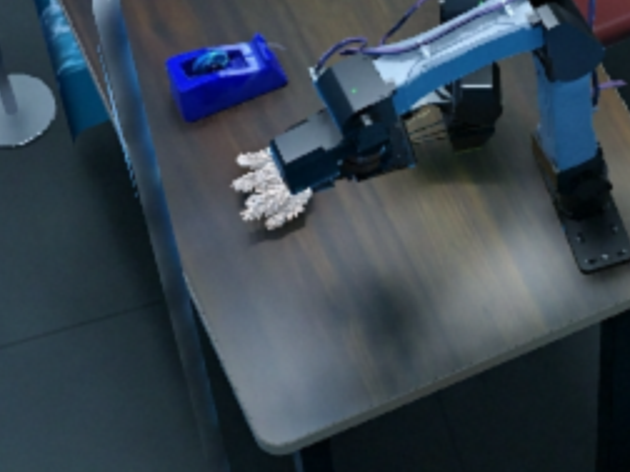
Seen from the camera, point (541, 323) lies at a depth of 3.11 m.
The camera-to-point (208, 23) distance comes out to 3.37 m.
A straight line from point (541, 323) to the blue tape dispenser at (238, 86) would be 0.50 m long.
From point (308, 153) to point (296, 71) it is 0.54 m.
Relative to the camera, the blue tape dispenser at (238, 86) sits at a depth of 3.27 m.
